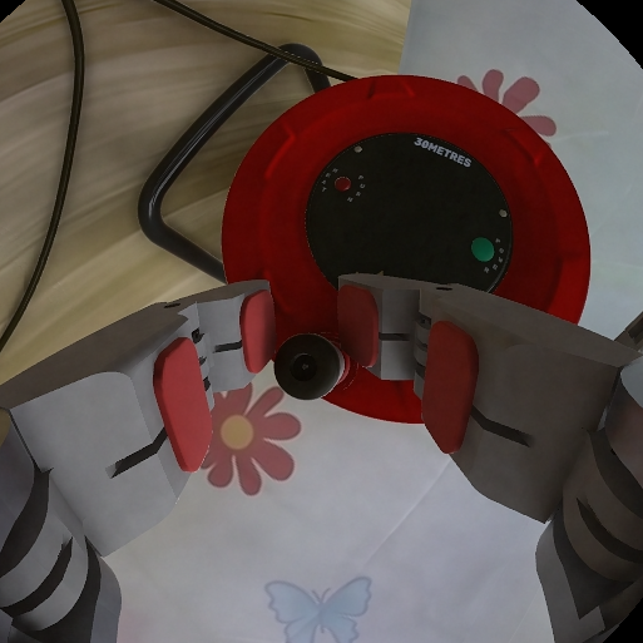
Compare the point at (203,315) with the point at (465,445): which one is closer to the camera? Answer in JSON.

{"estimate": "point at (465,445)"}

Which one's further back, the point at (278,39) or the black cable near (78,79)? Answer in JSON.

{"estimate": "point at (278,39)"}

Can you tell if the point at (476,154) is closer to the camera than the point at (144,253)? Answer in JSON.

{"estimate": true}

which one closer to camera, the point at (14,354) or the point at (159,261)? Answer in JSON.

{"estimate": "point at (14,354)"}

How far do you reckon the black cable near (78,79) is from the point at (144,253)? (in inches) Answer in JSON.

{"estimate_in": 6.3}

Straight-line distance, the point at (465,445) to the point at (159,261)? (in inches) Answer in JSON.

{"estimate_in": 10.7}

